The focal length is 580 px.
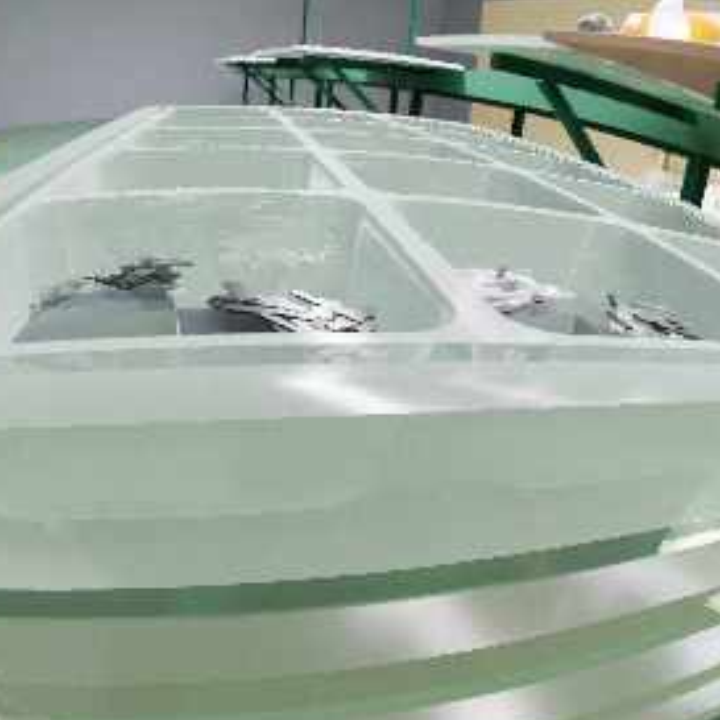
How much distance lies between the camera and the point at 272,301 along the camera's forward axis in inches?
5.21

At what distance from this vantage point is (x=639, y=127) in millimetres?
1176

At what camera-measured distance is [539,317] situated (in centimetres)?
15.4

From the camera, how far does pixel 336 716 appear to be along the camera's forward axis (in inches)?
5.59

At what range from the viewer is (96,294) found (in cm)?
14.2

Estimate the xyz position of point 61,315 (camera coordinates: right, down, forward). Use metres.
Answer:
(-0.074, -0.012, 0.131)

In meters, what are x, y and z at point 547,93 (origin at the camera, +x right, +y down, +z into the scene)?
(0.330, -0.465, 0.905)

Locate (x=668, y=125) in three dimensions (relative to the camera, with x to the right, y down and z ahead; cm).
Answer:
(68.6, -52.7, 109.4)

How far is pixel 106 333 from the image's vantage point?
4.95 inches

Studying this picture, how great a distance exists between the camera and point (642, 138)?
1.239 metres

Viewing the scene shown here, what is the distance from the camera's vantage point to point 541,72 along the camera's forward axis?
873 mm

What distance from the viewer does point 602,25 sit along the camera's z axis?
989 millimetres
